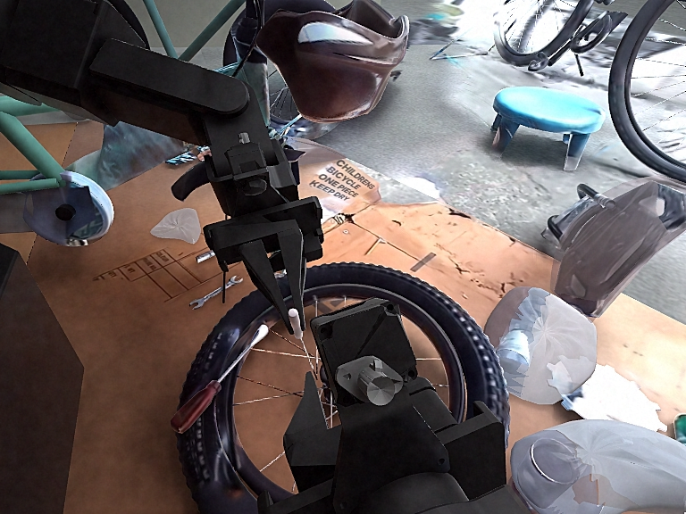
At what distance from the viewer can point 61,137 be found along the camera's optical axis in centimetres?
123.6

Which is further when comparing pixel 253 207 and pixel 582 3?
pixel 582 3

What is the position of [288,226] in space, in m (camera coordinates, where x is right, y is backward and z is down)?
(-0.046, -0.336, -0.026)

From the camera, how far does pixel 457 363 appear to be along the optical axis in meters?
0.547

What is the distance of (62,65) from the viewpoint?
376 mm

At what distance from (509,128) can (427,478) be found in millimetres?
1323

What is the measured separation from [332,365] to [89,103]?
421mm

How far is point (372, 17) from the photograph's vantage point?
0.605 m

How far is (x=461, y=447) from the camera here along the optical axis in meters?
0.160

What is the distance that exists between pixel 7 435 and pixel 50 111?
1.609 ft

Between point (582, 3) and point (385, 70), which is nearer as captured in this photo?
point (385, 70)

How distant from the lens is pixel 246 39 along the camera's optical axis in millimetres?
548

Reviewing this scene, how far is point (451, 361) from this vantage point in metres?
0.550

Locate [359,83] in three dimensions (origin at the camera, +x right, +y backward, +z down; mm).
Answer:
(22, -529, -229)

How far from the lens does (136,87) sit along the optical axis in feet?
1.242

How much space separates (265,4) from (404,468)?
1230 millimetres

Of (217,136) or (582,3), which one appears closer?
(217,136)
